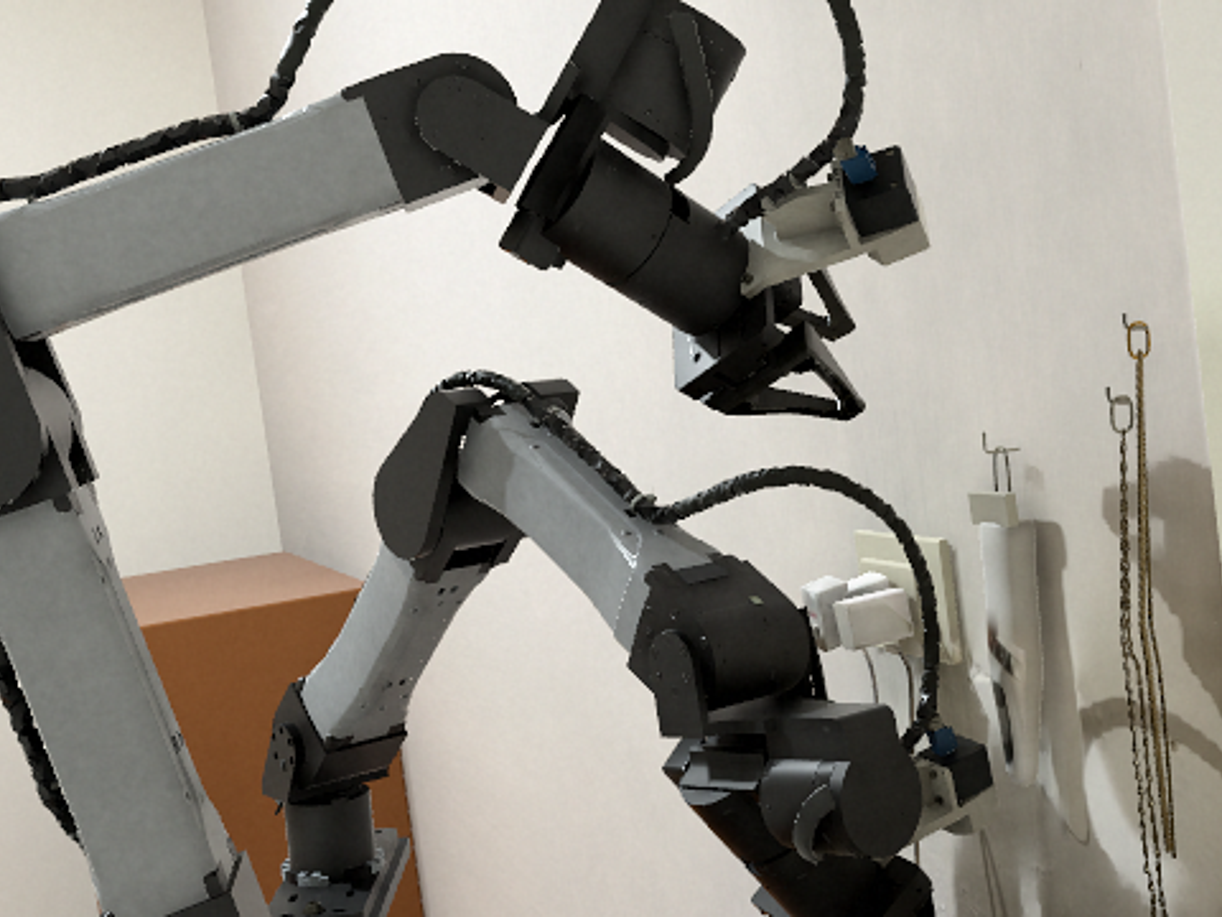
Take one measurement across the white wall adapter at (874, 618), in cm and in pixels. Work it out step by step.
True size ≈ 4.5 cm
Edge pixels: (837, 628), (908, 610)
Size in the image = √((908 − 837)² + (628 − 610)²) = 73 px
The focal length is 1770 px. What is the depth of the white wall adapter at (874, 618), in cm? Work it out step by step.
Distance from the camera = focal length × true size / size in the image = 1770 × 4.5 / 73 = 109.1 cm
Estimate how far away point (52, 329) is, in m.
0.79
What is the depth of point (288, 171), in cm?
78.5
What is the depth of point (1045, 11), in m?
0.91
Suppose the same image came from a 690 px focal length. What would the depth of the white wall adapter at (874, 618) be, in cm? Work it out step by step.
Distance from the camera = focal length × true size / size in the image = 690 × 4.5 / 73 = 42.5 cm
